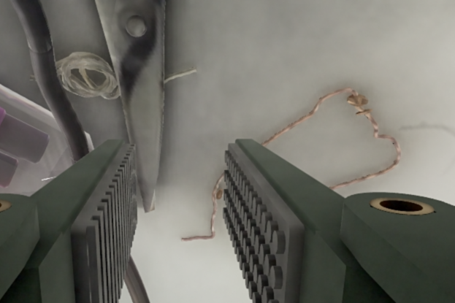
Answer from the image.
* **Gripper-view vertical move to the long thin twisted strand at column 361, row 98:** Up
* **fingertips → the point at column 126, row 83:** 34mm
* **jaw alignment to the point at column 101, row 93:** 23mm left; 22mm up
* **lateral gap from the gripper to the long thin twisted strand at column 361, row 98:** 55mm right
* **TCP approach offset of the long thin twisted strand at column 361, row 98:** 23mm
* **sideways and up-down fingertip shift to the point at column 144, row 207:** 12mm left; 19mm down
